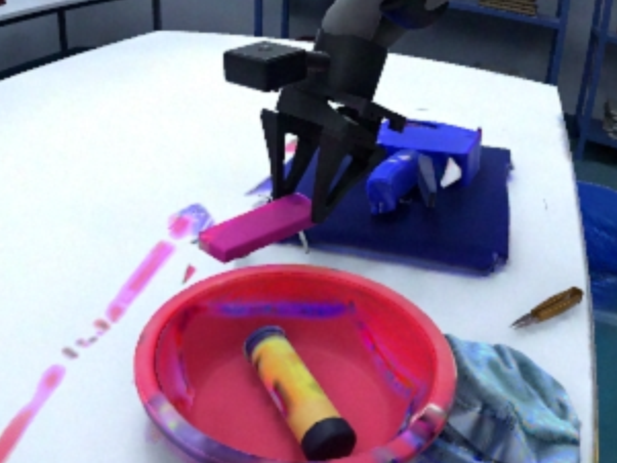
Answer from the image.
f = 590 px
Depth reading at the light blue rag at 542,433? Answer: 320 mm
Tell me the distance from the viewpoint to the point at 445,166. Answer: 609 mm
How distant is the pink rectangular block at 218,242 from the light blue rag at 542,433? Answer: 249 mm
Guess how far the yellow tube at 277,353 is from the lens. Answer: 350 mm
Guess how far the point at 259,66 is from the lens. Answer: 360 mm
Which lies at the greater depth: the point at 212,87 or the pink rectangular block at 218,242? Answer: The point at 212,87
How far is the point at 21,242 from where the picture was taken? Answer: 508 mm
